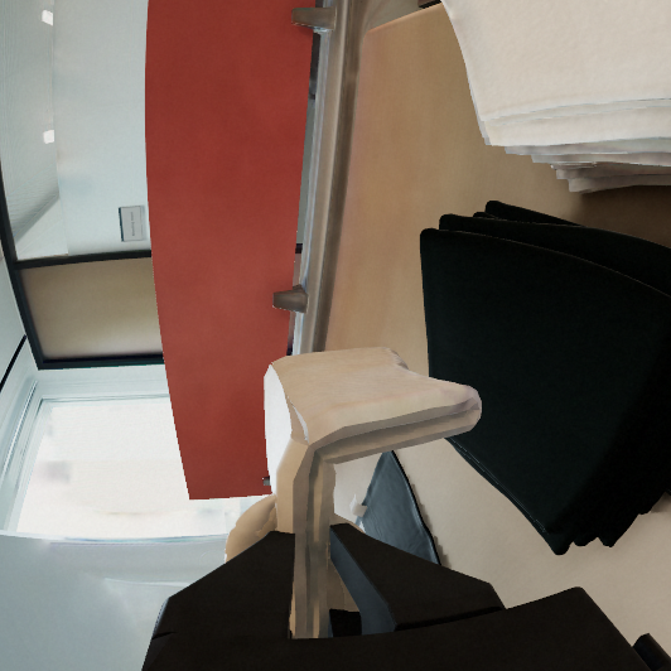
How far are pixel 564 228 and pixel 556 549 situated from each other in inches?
7.09

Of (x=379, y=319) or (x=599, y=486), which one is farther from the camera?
(x=379, y=319)

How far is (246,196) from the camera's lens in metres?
0.714

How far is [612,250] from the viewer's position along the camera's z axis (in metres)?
0.152

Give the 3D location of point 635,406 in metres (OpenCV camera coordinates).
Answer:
(0.138, 0.029, 0.136)

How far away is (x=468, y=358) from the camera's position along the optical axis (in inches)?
9.52

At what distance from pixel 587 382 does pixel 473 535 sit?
0.918 ft

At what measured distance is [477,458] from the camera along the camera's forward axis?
0.253m

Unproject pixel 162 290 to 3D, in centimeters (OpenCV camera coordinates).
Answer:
(-37.2, -10.1, 76.4)

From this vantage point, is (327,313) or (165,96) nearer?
(165,96)

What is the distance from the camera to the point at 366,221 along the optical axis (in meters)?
0.633

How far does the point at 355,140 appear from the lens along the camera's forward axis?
2.122ft

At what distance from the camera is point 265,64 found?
0.581 m

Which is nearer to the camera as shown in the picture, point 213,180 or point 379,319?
point 379,319

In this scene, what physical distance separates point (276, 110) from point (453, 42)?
15.72 inches

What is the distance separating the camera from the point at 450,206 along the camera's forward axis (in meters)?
0.403

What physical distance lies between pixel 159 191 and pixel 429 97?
20.43 inches
